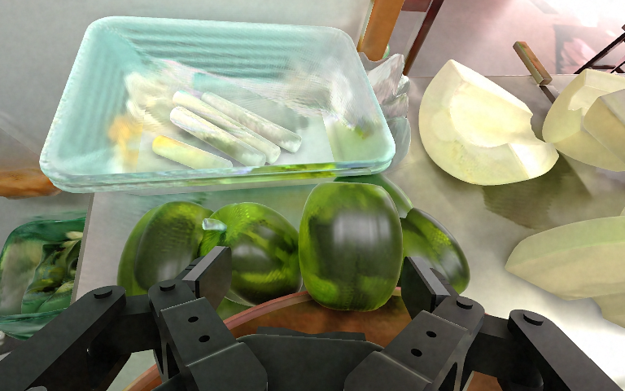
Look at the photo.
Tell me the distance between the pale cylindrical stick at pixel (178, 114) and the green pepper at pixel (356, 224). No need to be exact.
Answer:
The segment joining the pale cylindrical stick at pixel (178, 114) and the green pepper at pixel (356, 224) has a length of 27 centimetres.
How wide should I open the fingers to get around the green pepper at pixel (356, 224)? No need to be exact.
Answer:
The green pepper at pixel (356, 224) is approximately 8 centimetres in width.
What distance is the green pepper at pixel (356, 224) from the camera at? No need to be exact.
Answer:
The estimated depth of the green pepper at pixel (356, 224) from the camera is 21 centimetres.
